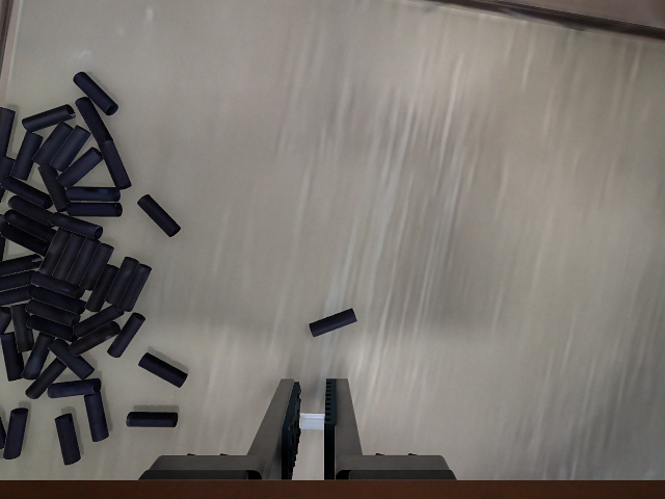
[request] Need to know how much deeper the spot at pixel (48,122) is than the spot at pixel (330,402).
a: 1.7 in
b: 1.2 in
[reply] b
[request] farther from camera: the spot at pixel (239,470) or the spot at pixel (86,166)?
a: the spot at pixel (239,470)
b: the spot at pixel (86,166)
[reply] b
[request] Could you figure out which of the loose black sleeve near (167,221) and the spot at pixel (351,494) is farther away?
a: the loose black sleeve near (167,221)
b: the spot at pixel (351,494)
[reply] a
[request] From the camera, how far is the spot at pixel (80,133)?
a: 6.6 in
b: 22.7 in
c: 12.3 in
[reply] a
[request] I need the actual distance from the loose black sleeve near (167,221) to the spot at pixel (239,470), not the on-screen one.
a: 4.5 in
b: 2.3 in
c: 3.2 in
d: 1.6 in
[reply] a
